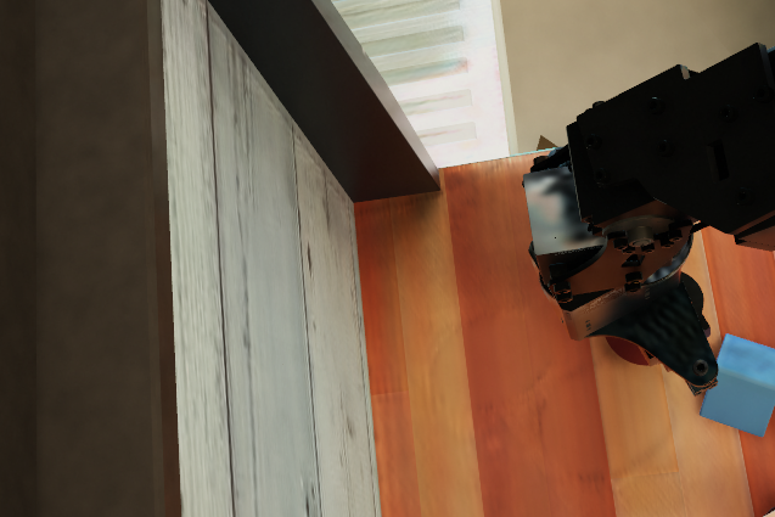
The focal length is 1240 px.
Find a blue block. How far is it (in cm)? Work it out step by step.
Location: (753, 392)
Endpoints: (731, 426), (758, 344)
Size in pixels = √((758 - 731)² + (426 - 344)²) = 86 px
Physical size ≈ 4.0 cm
Depth = focal length · physical size / size in pixels = 1240 · 4.0 / 86 = 57.7 cm
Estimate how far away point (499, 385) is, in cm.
59.4
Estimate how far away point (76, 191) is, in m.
0.260
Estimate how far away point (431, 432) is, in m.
0.594
